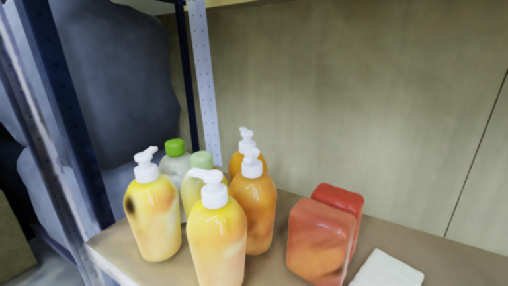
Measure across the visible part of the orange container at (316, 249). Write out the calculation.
Physical size ≈ 12.8 cm
Edge pixels: (310, 282), (325, 204)
Size in the image = sqrt((325 - 310)^2 + (282 - 204)^2) = 79 px
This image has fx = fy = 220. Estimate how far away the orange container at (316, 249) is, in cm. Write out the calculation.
Depth = focal length * physical size / size in the image = 220 * 12.8 / 79 = 35.6 cm
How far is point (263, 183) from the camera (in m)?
0.374
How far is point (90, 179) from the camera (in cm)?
46.3
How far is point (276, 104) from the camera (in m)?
0.586
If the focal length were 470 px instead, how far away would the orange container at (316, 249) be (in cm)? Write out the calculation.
Depth = focal length * physical size / size in the image = 470 * 12.8 / 79 = 76.2 cm
